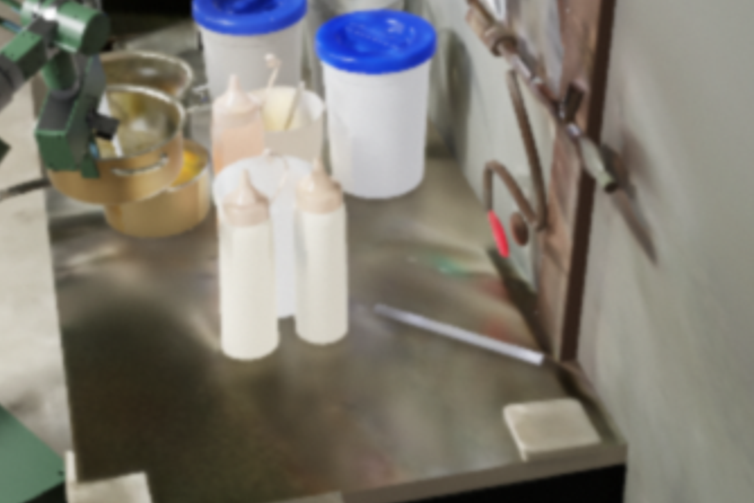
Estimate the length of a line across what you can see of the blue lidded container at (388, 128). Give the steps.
True size ≈ 14.9 cm
Edge pixels: (327, 130), (426, 128)
Size in pixels = √((426 − 327)² + (130 − 128)²) = 99 px
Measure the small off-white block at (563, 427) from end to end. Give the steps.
True size ≈ 10.3 cm
Edge pixels: (512, 434), (593, 424)
Size in pixels = √((593 − 512)² + (434 − 424)²) = 82 px
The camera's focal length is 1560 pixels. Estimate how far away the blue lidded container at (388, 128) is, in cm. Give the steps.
Distance from the camera = focal length × true size / size in pixels = 1560 × 14.9 / 99 = 234.8 cm
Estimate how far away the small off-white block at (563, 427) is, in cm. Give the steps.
Distance from the camera = focal length × true size / size in pixels = 1560 × 10.3 / 82 = 196.0 cm
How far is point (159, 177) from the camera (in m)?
2.12
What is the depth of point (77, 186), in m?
2.11
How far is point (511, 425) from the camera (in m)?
1.91
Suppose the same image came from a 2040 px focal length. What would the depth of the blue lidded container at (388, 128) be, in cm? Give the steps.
Distance from the camera = focal length × true size / size in pixels = 2040 × 14.9 / 99 = 307.0 cm
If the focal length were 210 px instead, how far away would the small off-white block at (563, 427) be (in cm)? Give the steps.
Distance from the camera = focal length × true size / size in pixels = 210 × 10.3 / 82 = 26.4 cm
